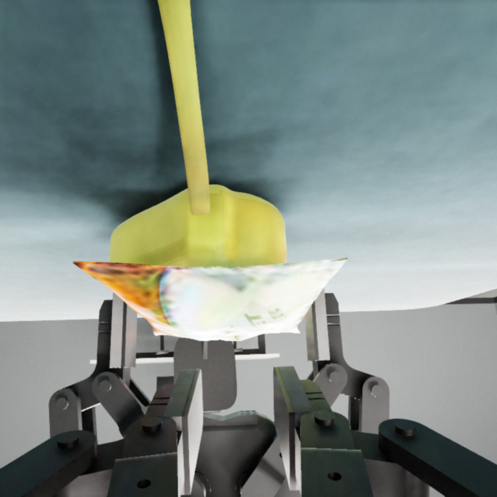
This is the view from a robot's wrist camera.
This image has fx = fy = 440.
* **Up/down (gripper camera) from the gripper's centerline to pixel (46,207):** up
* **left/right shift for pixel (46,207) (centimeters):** 8.7 left
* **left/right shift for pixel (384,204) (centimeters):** 7.2 right
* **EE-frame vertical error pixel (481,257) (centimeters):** 2.8 up
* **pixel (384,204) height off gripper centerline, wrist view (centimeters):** 6.7 up
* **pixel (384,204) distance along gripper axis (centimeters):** 7.0
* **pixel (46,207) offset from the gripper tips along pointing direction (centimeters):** 6.3
